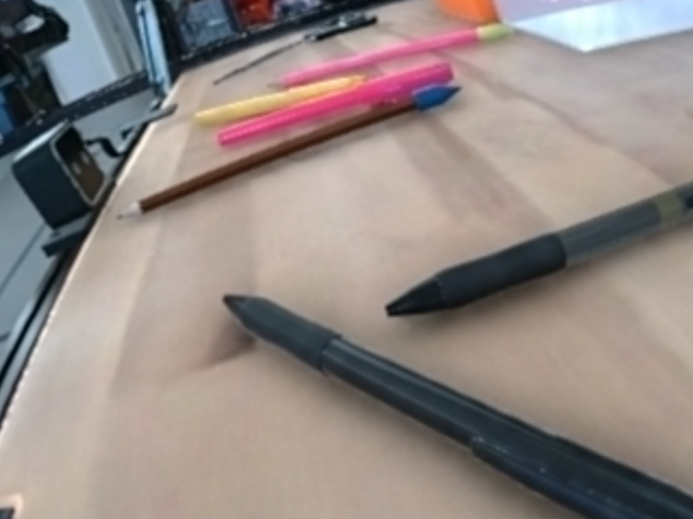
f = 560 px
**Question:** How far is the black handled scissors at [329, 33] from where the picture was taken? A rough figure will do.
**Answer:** ~53cm.

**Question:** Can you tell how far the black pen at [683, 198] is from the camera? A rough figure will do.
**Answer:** ~14cm.

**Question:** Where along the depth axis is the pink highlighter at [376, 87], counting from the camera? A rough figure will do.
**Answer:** ~29cm.

